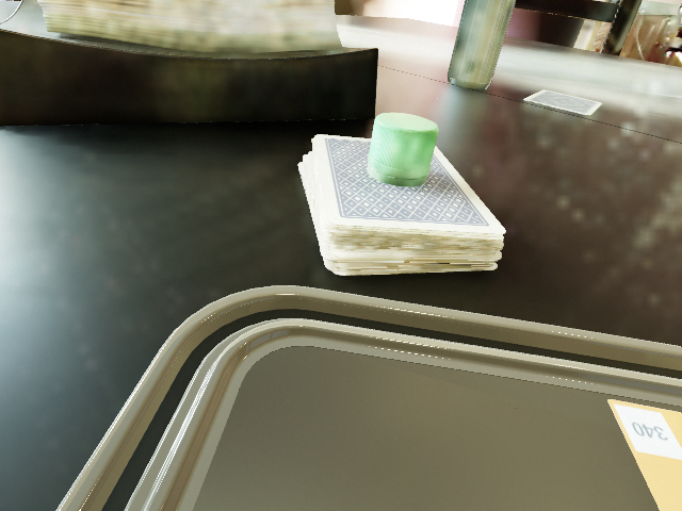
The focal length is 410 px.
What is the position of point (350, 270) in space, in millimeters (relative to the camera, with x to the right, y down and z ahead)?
(3, 5, 135)

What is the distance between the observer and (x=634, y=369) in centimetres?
11.5

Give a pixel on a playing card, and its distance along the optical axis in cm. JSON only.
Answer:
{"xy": [357, 197], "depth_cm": 14.8}

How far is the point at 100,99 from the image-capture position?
21.6cm

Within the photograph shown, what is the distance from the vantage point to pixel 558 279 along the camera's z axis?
0.149 meters

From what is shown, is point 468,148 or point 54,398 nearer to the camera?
point 54,398

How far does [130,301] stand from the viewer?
0.114m

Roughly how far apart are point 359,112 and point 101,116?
15.8 cm

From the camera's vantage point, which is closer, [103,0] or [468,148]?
[103,0]

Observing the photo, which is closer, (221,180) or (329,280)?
(329,280)

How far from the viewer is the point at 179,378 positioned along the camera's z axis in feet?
0.312

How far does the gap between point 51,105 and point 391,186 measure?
18.1cm

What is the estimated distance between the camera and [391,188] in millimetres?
158

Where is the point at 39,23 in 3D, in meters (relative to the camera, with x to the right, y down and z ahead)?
(-0.192, -0.148, 0.261)

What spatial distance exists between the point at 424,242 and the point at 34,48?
0.207 metres

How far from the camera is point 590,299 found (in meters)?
0.140

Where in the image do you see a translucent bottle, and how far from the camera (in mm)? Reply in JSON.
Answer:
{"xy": [486, 39], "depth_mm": 404}

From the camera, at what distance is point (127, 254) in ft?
0.431

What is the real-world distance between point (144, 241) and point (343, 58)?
0.614ft
